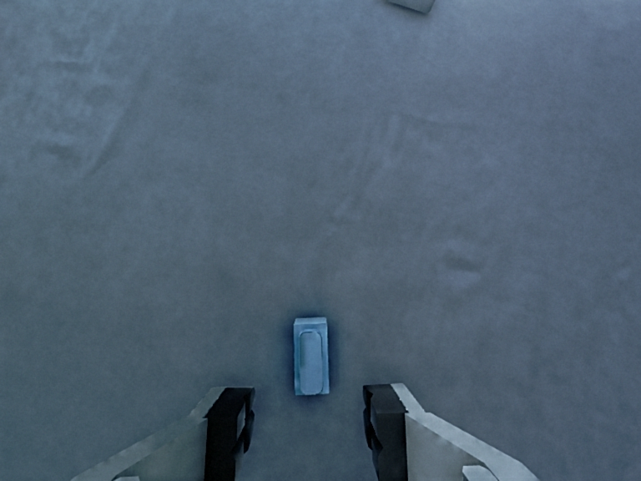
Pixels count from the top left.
the surface at <146, 356> z distance from camera: 102 mm
the surface at <79, 92> z distance from camera: 117 mm
the surface at <369, 14> z distance from camera: 126 mm
the surface at <58, 373> z distance from camera: 100 mm
the surface at <65, 328> z distance from camera: 103 mm
the surface at <293, 146> z distance from camera: 116 mm
the surface at <532, 425> z-depth: 101 mm
